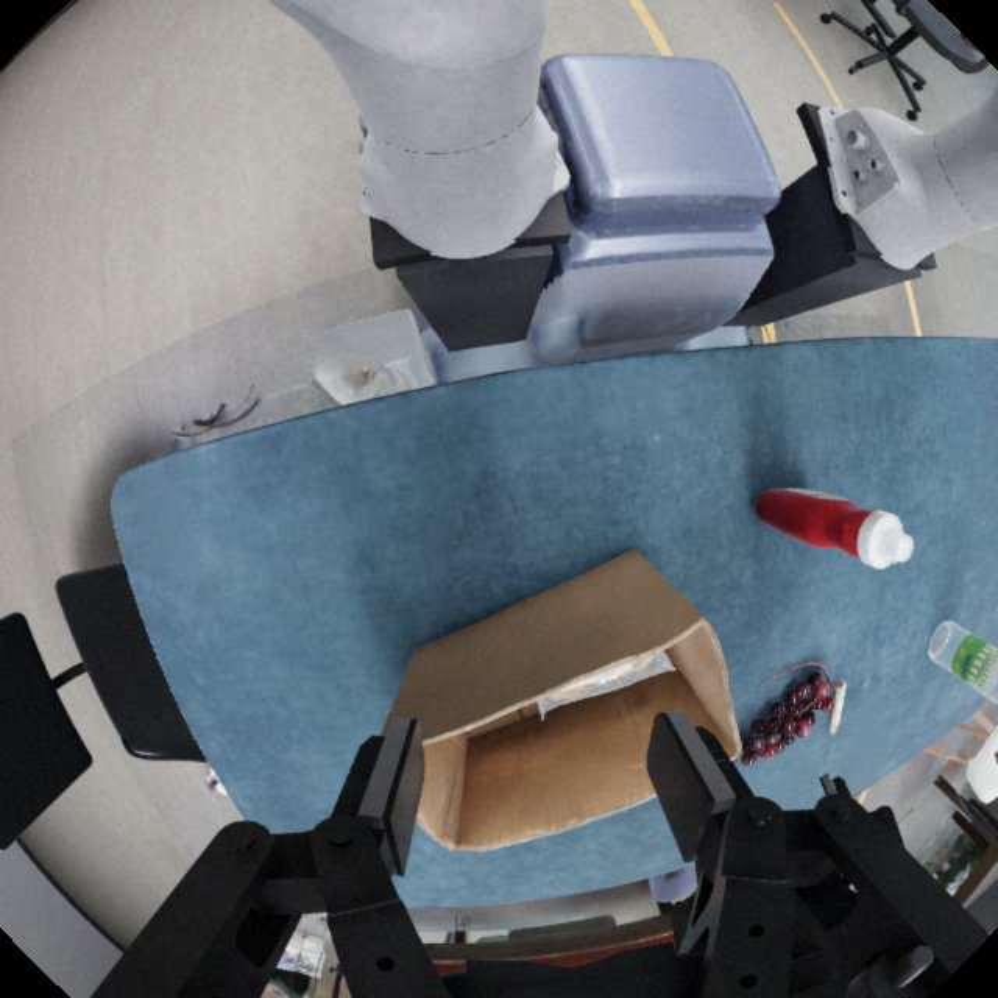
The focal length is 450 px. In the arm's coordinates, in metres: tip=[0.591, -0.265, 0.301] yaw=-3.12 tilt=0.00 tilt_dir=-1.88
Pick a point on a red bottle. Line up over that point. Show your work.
Red bottle: at (791, 512)
Going straight down, the gripper lands at: (510, 520)
Gap right in the image ≈ 0.236 m
Gap up in the image ≈ 0.018 m
Image right, in the arm's axes = (cos(yaw), sin(yaw)) = (cos(-3.12), sin(-3.12)) = (-1.000, -0.022)
Image up, in the arm's axes = (-sin(yaw), cos(yaw)) = (0.022, -1.000)
Move = gap right × image right + gap up × image up = 0.236 × (-1.000, -0.022) + 0.018 × (0.022, -1.000) = (-0.236, -0.023) m
Goal = tip + move = (0.591, -0.265) + (-0.236, -0.023) = (0.355, -0.288) m
Length of the move = √((-0.236)² + (-0.023)²) = 0.237 m
Lined up before moving (within 0.02 m)? 0.237 ≥ 0.02, so no
